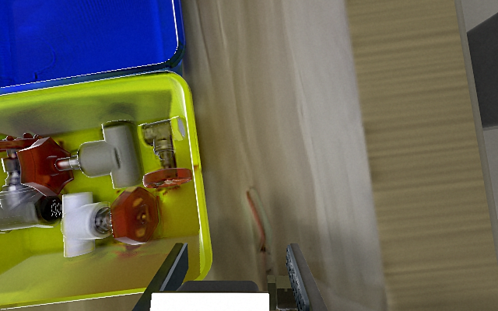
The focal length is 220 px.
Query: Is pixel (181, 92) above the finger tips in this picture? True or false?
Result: True
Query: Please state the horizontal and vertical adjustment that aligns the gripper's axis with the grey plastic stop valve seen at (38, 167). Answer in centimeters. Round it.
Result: 20 centimeters to the left and 5 centimeters up
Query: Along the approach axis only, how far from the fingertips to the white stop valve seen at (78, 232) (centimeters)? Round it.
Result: 6 centimeters
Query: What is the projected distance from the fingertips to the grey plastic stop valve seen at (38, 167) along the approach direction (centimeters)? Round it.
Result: 7 centimeters
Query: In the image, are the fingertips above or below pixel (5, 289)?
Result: Above
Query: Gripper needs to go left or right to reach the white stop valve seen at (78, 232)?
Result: Left
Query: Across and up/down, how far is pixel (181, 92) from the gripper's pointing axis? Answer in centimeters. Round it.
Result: 5 centimeters to the left and 12 centimeters up
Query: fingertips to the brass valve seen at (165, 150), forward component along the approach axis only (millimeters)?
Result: 83 millimeters
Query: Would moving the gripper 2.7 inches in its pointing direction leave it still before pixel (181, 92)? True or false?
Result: False
